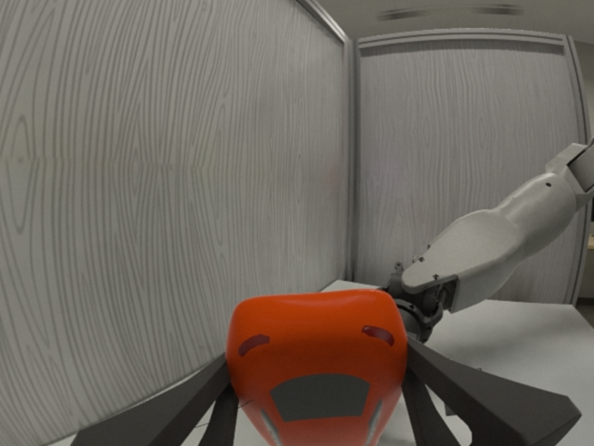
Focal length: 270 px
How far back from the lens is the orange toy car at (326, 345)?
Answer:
around 8.2 centimeters
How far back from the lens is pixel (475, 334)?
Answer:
around 40.0 centimeters
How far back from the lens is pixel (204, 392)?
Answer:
around 6.9 centimeters
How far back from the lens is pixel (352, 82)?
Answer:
around 73.9 centimeters
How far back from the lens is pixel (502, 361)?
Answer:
around 30.4 centimeters
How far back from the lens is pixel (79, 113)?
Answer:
around 19.7 centimeters
